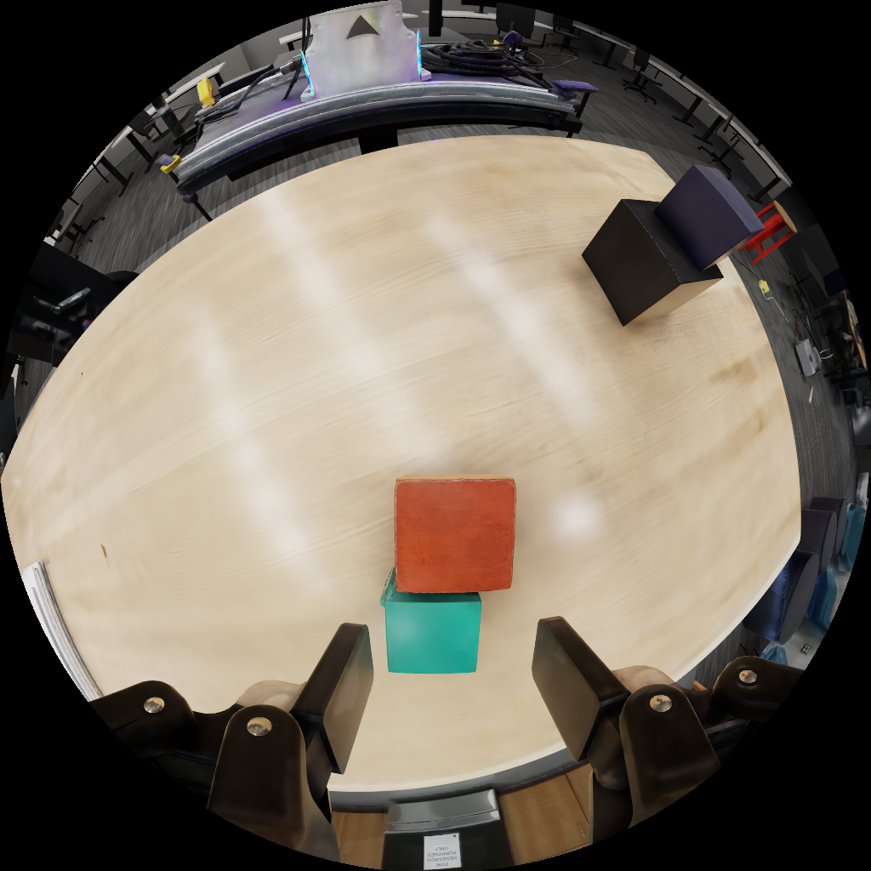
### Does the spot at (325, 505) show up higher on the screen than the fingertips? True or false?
True

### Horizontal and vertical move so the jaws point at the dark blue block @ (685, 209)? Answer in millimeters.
142 millimeters to the right and 194 millimeters up

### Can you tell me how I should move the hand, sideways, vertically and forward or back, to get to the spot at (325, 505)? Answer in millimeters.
70 millimeters to the left, 25 millimeters up and 96 millimeters forward

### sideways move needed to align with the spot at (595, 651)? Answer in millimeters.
114 millimeters to the right

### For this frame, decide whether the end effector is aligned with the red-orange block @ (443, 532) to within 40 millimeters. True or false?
True

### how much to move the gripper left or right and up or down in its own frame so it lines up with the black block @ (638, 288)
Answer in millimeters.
128 millimeters to the right and 161 millimeters up

